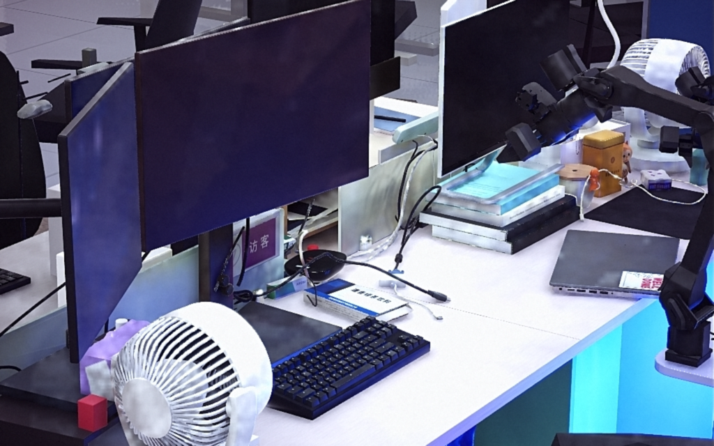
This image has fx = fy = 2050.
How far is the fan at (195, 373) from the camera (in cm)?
292.9
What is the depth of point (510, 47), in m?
4.15
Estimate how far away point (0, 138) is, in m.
4.81
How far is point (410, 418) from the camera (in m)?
3.35
